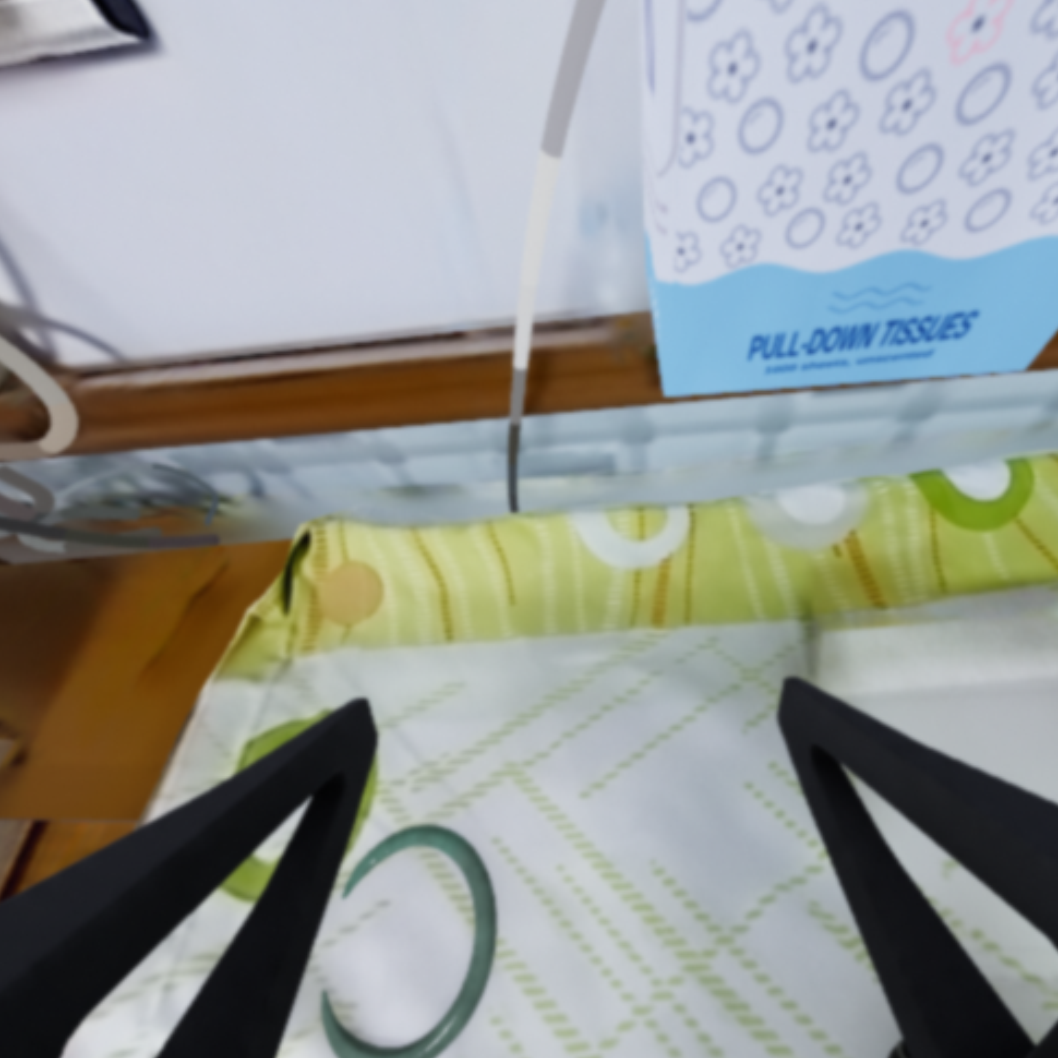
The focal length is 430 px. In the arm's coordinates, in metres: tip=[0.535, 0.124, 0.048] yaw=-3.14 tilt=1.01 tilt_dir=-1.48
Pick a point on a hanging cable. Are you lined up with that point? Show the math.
Hanging cable: at (585, 29)
Going straight down, the gripper lands at: (615, 759)
Gap right in the picture ~ 0.018 m (measured parallel to the ground, though from here the point appears left of the landing spot)
Gap up in the picture ~ 0.115 m
Picture right, in the arm's axes = (cos(yaw), sin(yaw)) = (cos(-3.14), sin(-3.14)) = (-1.000, -0.002)
Picture up, in the arm's axes = (-sin(yaw), cos(yaw)) = (0.002, -1.000)
Move = gap right * picture right + gap up * picture up = 0.018 * (-1.000, -0.002) + 0.115 * (0.002, -1.000) = (-0.018, -0.115) m
Goal = tip + move = (0.535, 0.124) + (-0.018, -0.115) = (0.517, 0.009) m
Distance to move = sqrt((-0.018)**2 + (-0.115)**2) = 0.116 m
Lined up (within 0.02 m)? 0.116 >= 0.02, so no
